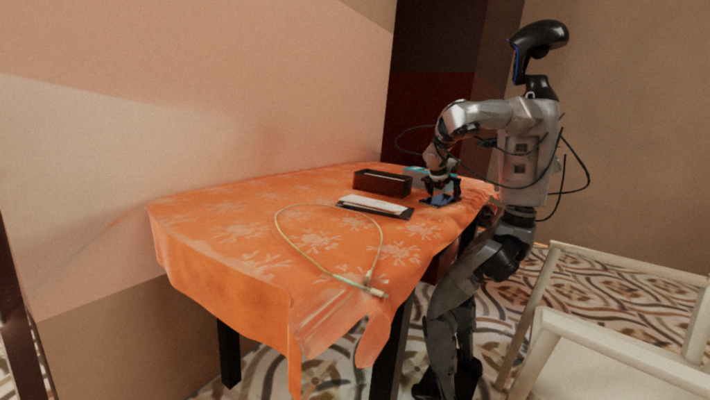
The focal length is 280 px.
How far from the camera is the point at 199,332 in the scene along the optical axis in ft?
3.237

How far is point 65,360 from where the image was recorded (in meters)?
0.689

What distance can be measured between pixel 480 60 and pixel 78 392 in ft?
6.467

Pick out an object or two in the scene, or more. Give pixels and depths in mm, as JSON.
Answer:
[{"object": "flat dark box", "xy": [409, 213], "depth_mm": 750}, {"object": "white phone packaging", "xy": [380, 205], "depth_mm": 752}, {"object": "smartphone", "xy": [440, 203], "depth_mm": 863}, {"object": "open phone box", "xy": [396, 189], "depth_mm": 900}, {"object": "thin beige cable", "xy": [381, 293], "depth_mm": 408}, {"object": "white plastic chair", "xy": [548, 364], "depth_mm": 720}]

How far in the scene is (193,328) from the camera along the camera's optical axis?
38.00 inches

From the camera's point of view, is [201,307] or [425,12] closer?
[201,307]

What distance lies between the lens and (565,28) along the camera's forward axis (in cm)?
68.6

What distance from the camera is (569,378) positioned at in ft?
2.238

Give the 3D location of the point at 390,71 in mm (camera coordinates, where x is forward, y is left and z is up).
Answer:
(1672, -212, 764)

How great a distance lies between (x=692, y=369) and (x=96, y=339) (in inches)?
49.47

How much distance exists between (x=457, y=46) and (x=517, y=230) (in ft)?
3.559

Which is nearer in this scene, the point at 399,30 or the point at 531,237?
the point at 531,237

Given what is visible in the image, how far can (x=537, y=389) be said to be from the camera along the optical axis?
64.8 cm

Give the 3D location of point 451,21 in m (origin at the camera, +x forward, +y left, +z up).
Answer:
(1.442, -0.496, 0.915)

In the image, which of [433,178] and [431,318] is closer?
[433,178]

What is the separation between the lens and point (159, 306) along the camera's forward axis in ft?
2.792

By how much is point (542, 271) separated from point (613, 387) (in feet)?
1.149

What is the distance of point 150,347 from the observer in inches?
33.64
